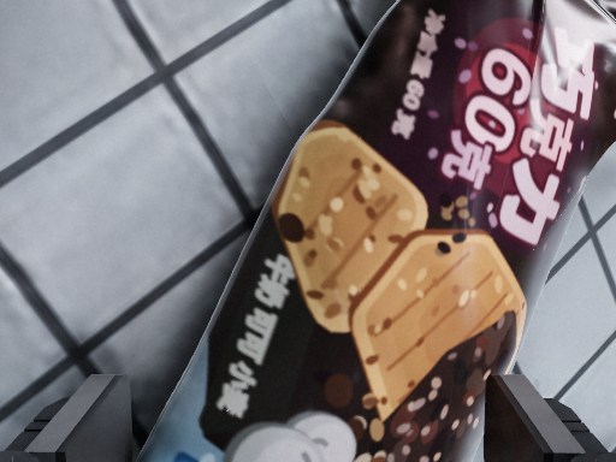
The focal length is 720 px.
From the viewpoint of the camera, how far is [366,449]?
147mm

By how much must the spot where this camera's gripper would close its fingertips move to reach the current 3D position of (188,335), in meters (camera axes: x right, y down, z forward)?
(-0.027, -0.016, 0.009)

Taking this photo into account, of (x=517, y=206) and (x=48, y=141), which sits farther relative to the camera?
(x=517, y=206)

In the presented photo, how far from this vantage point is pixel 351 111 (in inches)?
6.11

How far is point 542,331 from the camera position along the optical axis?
22.2 centimetres

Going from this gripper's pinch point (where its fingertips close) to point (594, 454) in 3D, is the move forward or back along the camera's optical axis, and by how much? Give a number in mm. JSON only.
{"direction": "back", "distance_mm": 43}

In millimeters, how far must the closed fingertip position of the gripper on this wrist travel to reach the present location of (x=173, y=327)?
35

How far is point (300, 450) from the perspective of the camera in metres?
0.142

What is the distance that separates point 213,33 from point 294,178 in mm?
36

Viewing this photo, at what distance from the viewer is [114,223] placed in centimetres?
14.8

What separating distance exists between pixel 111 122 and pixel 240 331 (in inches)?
1.97

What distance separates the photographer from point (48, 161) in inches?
5.52

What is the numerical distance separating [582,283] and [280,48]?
0.421 feet

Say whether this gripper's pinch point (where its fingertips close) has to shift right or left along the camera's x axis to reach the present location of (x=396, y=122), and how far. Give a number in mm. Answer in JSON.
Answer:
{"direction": "right", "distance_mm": 19}

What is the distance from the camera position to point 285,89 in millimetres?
165

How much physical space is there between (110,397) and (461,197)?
8.2cm

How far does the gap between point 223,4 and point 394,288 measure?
0.071 meters

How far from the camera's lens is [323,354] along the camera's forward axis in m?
0.143

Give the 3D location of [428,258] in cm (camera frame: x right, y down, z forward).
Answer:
(2.5, 0.6, 14.9)

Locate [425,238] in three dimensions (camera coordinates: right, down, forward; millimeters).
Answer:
(24, 2, 149)

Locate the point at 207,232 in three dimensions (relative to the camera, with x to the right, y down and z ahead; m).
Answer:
(-0.022, 0.000, 0.158)

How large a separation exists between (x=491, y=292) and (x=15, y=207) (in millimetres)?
101

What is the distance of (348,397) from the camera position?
0.144 metres
